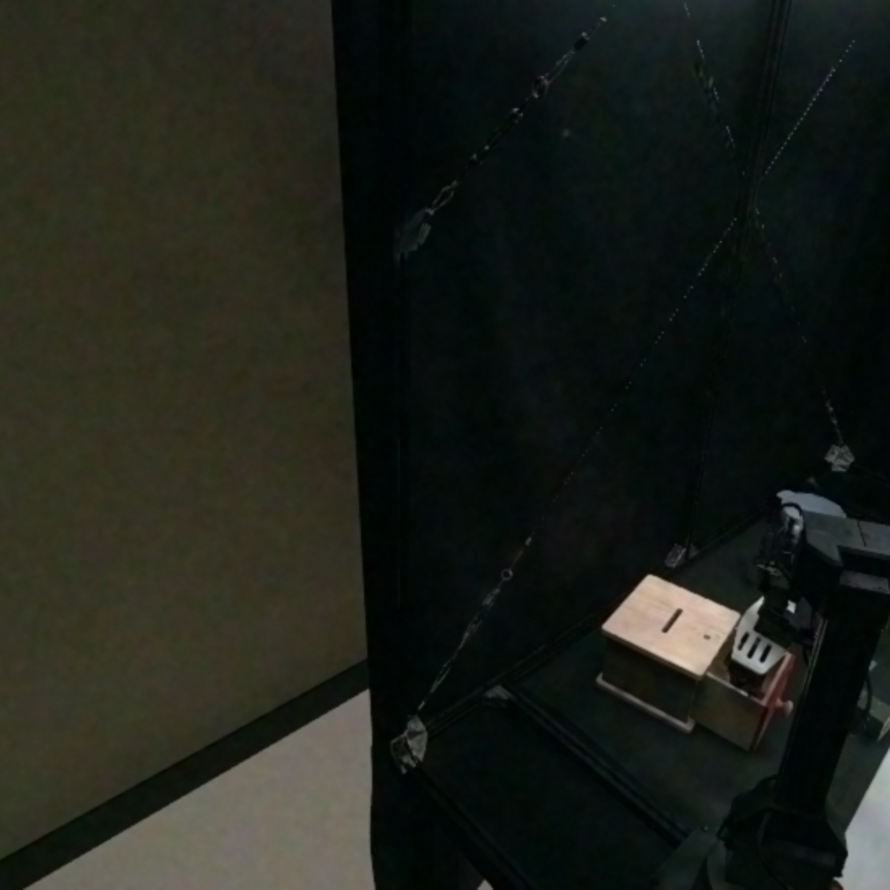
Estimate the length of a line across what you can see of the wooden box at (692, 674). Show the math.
Physical size ≈ 18.1 cm
Edges: (667, 723), (728, 608)
Size in pixels = √((728 − 667)² + (723 − 608)²) = 130 px
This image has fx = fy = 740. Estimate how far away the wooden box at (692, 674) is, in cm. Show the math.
Distance from the camera = focal length × physical size / size in pixels = 740 × 18.1 / 130 = 103.0 cm
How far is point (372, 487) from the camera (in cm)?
76.2
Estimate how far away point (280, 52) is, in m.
1.26
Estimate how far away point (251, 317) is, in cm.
139.5
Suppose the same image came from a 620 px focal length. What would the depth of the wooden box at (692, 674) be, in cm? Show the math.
Distance from the camera = focal length × physical size / size in pixels = 620 × 18.1 / 130 = 86.3 cm
